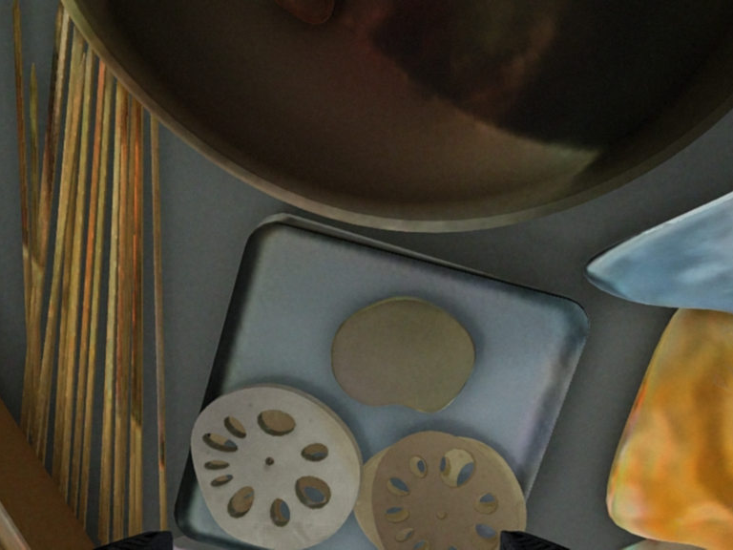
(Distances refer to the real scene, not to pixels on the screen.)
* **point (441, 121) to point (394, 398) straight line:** 119 mm
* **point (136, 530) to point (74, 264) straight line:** 140 mm
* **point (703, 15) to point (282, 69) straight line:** 169 mm
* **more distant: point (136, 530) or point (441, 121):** point (136, 530)
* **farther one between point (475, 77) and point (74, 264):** point (74, 264)
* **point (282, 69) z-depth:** 284 mm
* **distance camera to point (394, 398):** 305 mm
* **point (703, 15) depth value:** 277 mm
